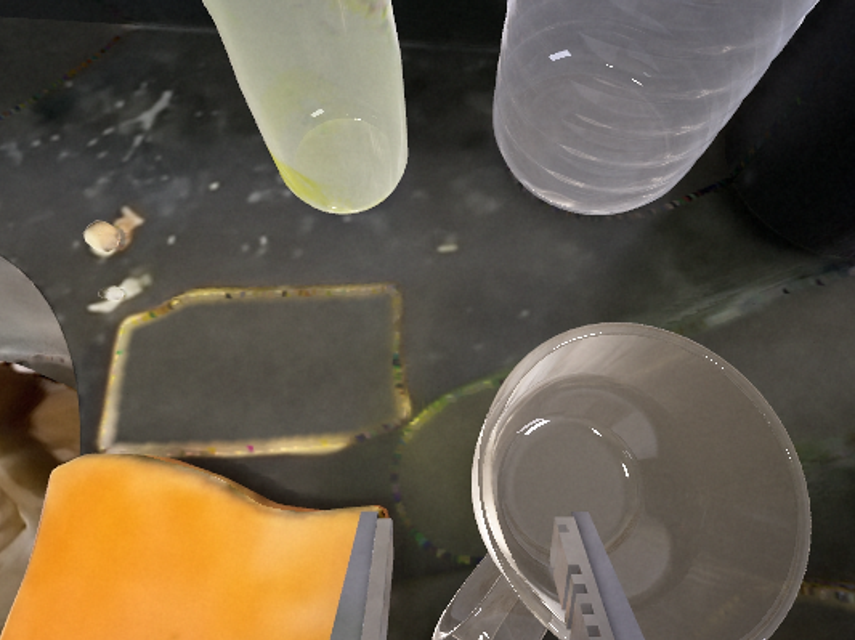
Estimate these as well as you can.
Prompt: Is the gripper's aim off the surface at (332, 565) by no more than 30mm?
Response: no

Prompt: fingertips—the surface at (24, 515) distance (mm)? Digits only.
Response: 336

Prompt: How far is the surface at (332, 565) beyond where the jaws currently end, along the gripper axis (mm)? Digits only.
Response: 35

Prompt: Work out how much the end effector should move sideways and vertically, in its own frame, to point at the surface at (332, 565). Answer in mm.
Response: left by 40 / down by 48

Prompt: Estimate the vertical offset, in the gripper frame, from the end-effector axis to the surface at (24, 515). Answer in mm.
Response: down by 148

